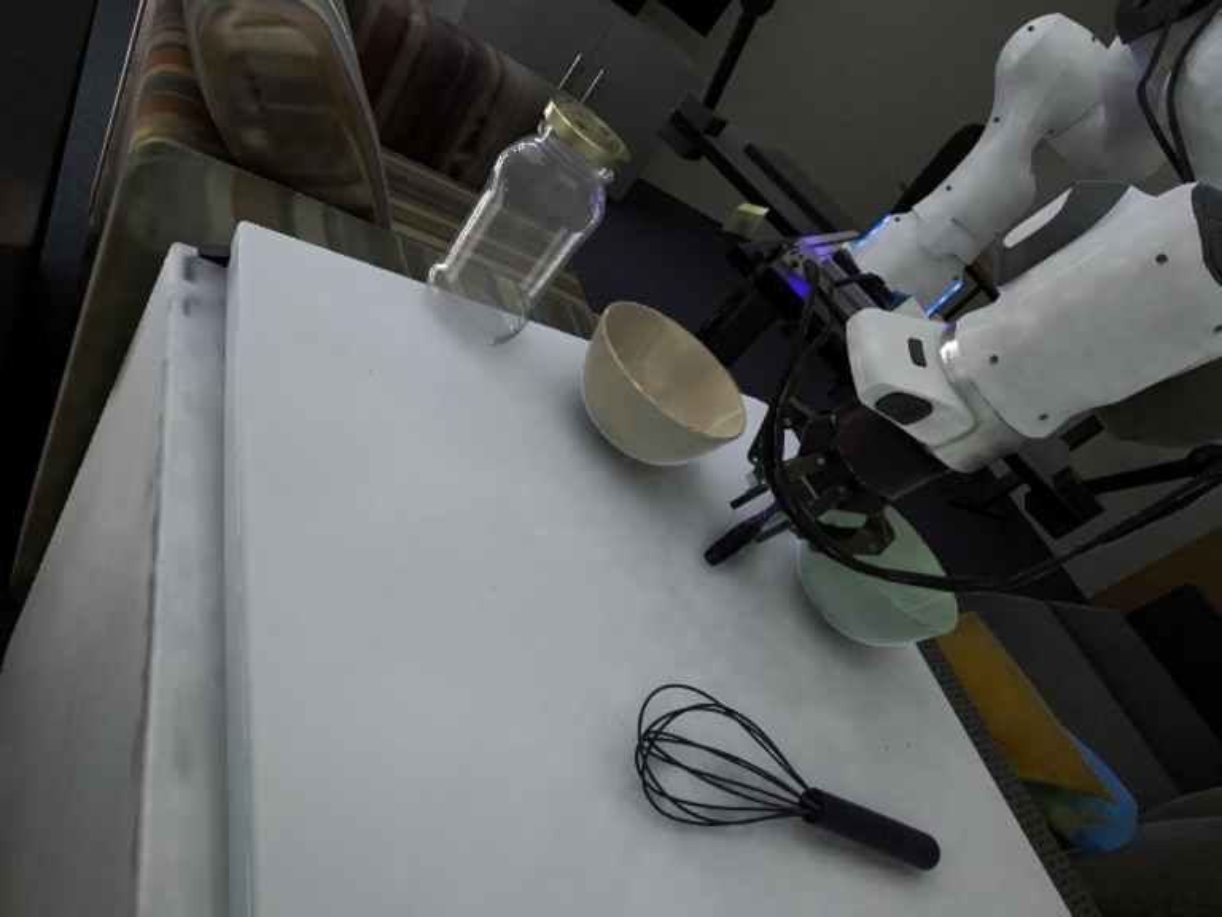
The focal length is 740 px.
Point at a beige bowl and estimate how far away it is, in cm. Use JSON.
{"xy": [637, 373], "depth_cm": 66.7}
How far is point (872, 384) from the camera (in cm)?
41.9
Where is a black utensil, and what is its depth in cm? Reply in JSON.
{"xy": [754, 526], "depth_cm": 63.3}
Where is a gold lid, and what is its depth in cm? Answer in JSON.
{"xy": [602, 148], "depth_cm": 49.0}
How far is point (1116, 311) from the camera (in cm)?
36.7
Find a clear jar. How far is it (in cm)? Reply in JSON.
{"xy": [565, 207], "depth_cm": 50.4}
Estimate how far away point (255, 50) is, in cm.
57.1
